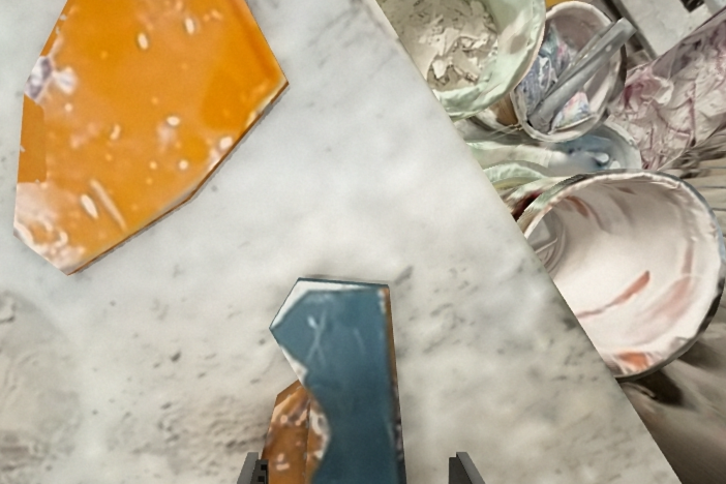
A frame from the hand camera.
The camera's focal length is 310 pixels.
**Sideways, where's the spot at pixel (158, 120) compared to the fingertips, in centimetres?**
left 7.8 centimetres

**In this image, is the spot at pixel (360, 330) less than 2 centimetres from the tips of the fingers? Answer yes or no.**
no

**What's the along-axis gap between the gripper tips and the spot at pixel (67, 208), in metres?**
0.028 metres

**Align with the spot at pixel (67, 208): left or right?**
left

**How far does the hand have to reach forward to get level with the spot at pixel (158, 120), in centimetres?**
2.6 centimetres

